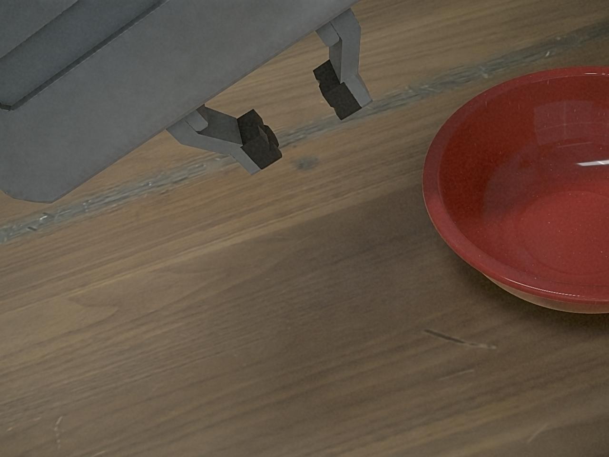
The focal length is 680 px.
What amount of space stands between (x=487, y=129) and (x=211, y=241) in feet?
0.611

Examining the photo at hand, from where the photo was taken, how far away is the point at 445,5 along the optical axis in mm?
557

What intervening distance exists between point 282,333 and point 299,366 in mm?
24

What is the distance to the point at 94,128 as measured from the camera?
235 millimetres

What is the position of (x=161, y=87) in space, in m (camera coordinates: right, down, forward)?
(-0.048, -0.047, 0.229)

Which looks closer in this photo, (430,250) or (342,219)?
(430,250)

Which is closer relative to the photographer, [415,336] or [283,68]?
[415,336]

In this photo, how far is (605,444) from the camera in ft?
1.013

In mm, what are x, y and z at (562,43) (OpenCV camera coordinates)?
(187, -134, 494)

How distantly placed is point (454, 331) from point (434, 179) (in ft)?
0.268

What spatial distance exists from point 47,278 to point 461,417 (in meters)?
0.284

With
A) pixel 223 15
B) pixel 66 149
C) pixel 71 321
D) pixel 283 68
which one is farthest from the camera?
pixel 283 68

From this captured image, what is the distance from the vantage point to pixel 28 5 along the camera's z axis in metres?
0.201

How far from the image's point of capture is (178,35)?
217 millimetres

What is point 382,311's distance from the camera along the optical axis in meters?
0.381

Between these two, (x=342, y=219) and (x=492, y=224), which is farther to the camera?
(x=342, y=219)

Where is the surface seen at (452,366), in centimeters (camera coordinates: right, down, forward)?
(7.6, 7.1, 35.0)

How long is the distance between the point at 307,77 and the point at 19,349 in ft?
0.941

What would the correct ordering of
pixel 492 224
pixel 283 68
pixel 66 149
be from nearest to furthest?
pixel 66 149, pixel 492 224, pixel 283 68

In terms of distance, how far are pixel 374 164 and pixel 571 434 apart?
0.212 metres

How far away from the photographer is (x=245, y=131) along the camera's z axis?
0.887ft

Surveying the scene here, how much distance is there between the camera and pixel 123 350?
40.4 cm

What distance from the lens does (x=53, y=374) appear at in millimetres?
404
